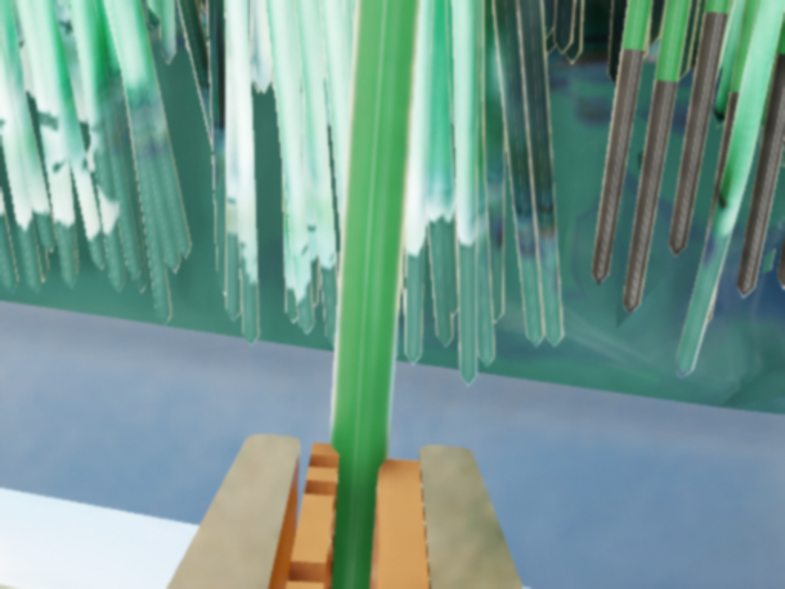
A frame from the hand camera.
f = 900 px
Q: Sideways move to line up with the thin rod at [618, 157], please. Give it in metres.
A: right 0.037 meters
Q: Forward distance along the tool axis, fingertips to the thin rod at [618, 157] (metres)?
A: around 0.074 meters
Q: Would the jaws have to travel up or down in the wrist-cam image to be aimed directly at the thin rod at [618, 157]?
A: up
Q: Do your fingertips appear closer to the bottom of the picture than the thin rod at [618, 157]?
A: yes
